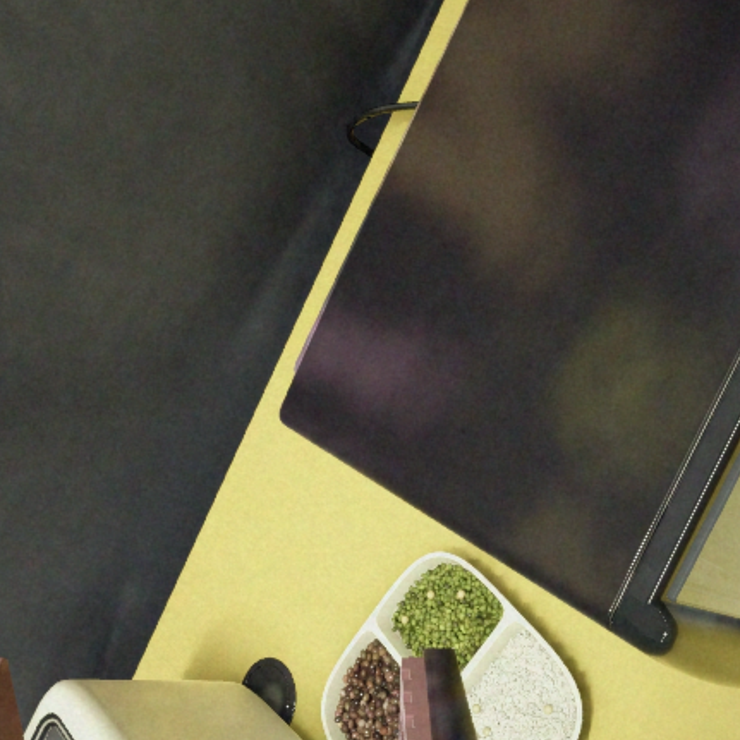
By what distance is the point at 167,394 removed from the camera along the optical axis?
30.85 inches

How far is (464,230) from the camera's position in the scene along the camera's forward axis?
0.405 meters

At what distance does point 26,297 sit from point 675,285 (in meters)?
0.499

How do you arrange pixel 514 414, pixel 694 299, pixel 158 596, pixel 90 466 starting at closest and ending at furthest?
pixel 694 299 < pixel 514 414 < pixel 90 466 < pixel 158 596

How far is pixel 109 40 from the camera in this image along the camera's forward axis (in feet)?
2.063

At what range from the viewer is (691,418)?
0.315m

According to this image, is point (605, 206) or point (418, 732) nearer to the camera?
point (418, 732)

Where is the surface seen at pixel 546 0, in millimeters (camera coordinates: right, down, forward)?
(80, -167, 413)

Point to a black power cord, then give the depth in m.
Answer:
[388, 107], 0.725 m

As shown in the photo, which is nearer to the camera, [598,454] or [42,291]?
[598,454]

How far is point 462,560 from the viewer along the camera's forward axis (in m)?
0.575

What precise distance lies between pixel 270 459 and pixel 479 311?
39.2 cm

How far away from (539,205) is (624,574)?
158mm

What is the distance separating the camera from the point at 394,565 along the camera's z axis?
63.3 centimetres

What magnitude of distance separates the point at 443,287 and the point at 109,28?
1.204 ft

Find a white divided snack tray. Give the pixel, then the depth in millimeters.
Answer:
[505, 630], 545 millimeters

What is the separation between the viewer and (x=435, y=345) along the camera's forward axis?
397mm

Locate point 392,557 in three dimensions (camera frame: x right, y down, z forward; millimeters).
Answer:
(16, 133, 636)

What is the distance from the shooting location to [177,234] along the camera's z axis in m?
0.721
